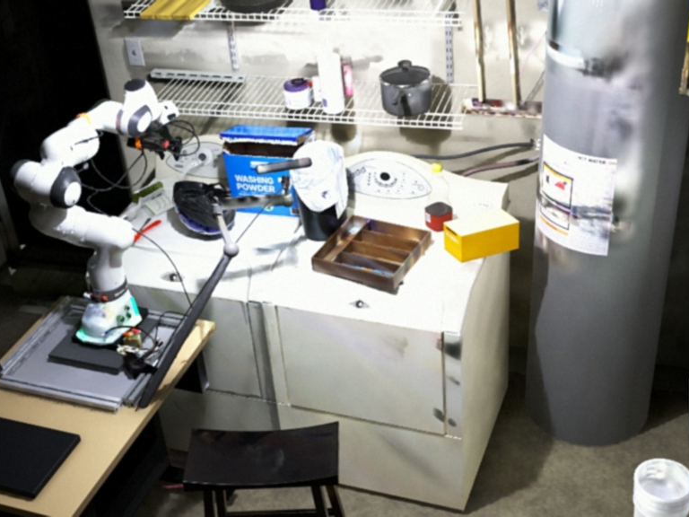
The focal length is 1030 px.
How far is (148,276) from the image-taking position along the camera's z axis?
358.4 centimetres

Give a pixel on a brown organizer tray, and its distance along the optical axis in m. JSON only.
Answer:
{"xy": [358, 239], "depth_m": 3.506}

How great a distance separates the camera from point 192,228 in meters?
3.594

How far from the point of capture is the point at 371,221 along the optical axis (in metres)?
3.564

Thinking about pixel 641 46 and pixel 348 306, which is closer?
pixel 641 46

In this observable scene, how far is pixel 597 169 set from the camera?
3270 millimetres

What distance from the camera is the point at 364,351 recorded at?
3.390 m

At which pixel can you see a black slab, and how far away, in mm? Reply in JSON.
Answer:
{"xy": [26, 454], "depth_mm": 2944}

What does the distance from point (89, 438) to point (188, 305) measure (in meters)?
0.690

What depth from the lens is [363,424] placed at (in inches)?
141.08

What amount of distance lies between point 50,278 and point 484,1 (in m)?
2.502

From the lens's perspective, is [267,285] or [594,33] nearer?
[594,33]

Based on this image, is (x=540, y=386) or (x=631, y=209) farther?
(x=540, y=386)

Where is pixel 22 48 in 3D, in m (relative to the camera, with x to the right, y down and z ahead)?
(-1.569, -1.026, 5.025)

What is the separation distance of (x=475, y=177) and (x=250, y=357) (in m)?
1.143

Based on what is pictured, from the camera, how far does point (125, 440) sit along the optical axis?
300.0 cm

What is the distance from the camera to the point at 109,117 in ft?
10.456

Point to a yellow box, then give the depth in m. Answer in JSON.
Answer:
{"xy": [498, 236], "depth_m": 3.378}

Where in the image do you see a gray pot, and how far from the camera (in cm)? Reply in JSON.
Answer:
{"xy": [418, 98], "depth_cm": 356.6}

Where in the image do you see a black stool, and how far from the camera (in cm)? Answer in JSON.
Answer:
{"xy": [281, 456], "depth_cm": 305.6}

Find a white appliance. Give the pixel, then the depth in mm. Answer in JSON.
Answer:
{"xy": [336, 355], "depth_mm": 3445}

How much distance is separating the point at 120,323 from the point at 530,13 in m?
1.756

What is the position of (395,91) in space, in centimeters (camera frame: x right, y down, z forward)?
(17.5, -57.9, 355.3)
